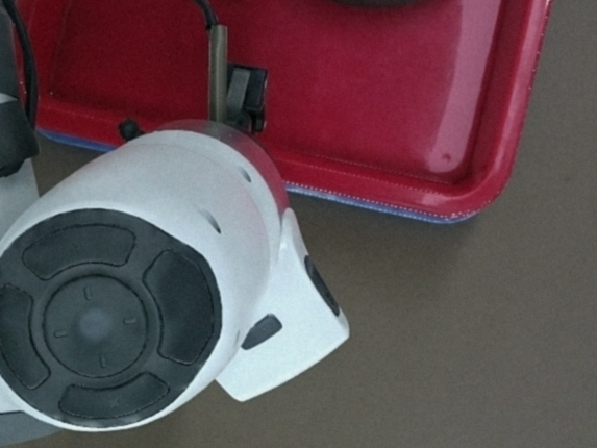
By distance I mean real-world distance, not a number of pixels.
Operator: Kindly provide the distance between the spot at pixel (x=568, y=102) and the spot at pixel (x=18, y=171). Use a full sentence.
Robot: A string stretched from the spot at pixel (x=568, y=102) to the spot at pixel (x=18, y=171) would measure 45.5 cm.
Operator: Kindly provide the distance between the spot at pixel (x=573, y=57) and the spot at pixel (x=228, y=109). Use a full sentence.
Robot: A string stretched from the spot at pixel (x=573, y=57) to the spot at pixel (x=228, y=109) would measure 28.8 cm.
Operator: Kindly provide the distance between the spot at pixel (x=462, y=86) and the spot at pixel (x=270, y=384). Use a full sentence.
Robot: A string stretched from the spot at pixel (x=462, y=86) to the spot at pixel (x=270, y=384) would measure 28.1 cm.
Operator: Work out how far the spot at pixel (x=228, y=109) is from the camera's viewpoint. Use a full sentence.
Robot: The z-distance from the camera to the spot at pixel (x=228, y=109) is 52.2 cm.
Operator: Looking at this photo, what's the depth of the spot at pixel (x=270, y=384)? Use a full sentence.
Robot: Relative to the camera, the spot at pixel (x=270, y=384) sits at a depth of 44.7 cm.
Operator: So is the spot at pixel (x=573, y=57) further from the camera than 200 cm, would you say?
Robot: no
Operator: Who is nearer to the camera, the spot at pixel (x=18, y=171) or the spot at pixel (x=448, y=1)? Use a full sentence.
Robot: In the depth comparison of the spot at pixel (x=18, y=171) and the spot at pixel (x=448, y=1), the closer one is the spot at pixel (x=18, y=171).
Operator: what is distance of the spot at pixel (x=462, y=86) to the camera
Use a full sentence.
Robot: The camera is separated from the spot at pixel (x=462, y=86) by 64.5 cm.
